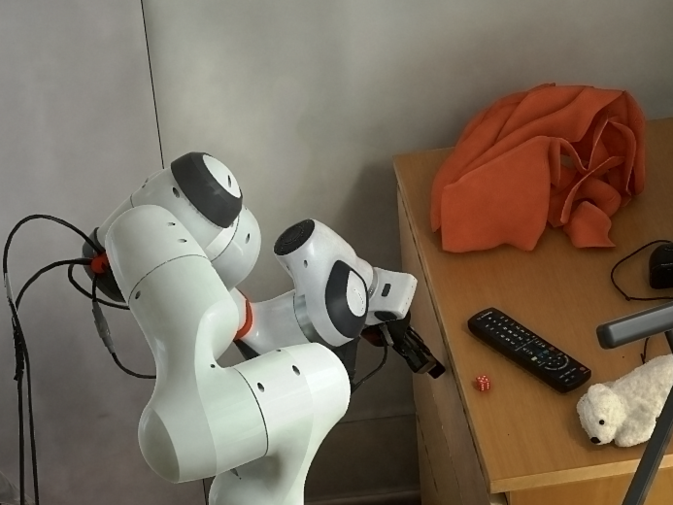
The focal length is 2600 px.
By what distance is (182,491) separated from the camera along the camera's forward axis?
4.385 m

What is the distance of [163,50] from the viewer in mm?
4009

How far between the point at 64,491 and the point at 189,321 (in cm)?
143.1

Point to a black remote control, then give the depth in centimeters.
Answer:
(529,358), 357.6 centimeters

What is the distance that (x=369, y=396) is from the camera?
445.6 centimetres

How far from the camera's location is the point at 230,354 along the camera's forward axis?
437.0 centimetres

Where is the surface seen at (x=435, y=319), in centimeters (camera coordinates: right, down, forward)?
(14.5, 9.9, 379.2)

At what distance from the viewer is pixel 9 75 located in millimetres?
3960

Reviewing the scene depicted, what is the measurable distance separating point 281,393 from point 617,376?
0.764 meters

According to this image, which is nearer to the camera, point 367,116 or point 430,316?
point 430,316

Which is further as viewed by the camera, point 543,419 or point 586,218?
point 586,218

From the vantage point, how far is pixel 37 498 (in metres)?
2.891

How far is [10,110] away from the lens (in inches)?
157.06

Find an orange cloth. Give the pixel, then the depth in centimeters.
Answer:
(486, 197), 380.2 centimeters

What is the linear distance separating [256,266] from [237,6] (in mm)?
496

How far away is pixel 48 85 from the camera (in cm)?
397.6

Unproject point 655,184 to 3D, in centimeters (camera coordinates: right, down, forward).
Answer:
(48.5, -10.4, 394.4)

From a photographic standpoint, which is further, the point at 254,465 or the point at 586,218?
the point at 586,218

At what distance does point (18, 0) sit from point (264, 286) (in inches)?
27.03
